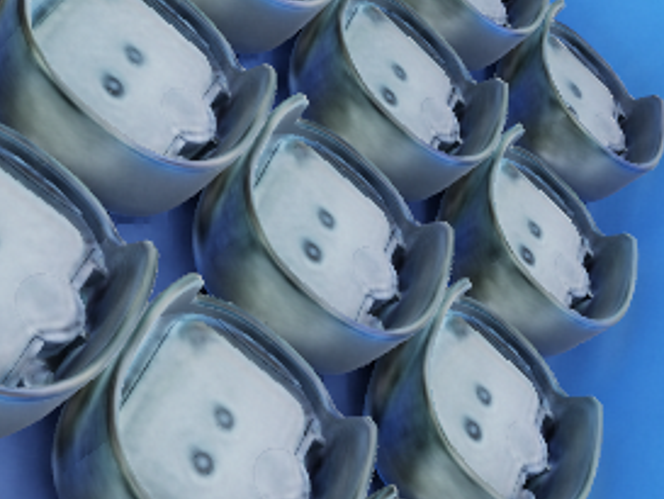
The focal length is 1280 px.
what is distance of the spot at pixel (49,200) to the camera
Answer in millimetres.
117

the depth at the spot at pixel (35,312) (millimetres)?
110

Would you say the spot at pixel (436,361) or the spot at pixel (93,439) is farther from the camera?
spot at pixel (436,361)

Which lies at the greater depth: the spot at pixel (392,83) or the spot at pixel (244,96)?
spot at pixel (392,83)

